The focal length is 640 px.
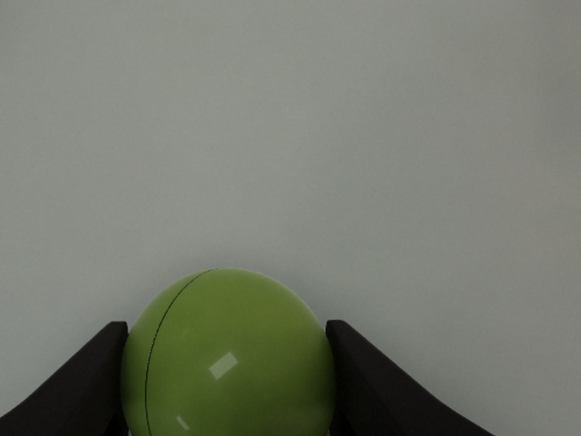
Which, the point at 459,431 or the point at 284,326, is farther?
the point at 284,326

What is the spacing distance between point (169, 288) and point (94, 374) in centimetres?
2.2

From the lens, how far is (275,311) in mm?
98

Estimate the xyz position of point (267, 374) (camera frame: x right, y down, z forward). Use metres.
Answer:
(-0.004, 0.021, 0.092)

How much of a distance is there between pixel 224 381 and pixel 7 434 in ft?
0.101

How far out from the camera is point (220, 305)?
96 millimetres

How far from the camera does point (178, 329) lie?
9.4 centimetres

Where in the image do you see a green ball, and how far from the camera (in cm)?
[265,403], 9.1 cm

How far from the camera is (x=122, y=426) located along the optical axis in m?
0.103

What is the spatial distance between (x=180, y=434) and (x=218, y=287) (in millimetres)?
21

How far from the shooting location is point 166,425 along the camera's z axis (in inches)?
3.62

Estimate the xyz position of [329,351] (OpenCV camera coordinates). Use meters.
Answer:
(0.005, 0.020, 0.104)

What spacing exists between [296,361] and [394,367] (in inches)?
0.53

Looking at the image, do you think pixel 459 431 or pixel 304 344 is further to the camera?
pixel 304 344

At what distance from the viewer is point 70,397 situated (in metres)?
0.077

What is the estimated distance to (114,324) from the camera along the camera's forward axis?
10.5 centimetres

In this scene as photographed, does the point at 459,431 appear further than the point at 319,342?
No

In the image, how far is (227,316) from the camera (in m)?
0.094
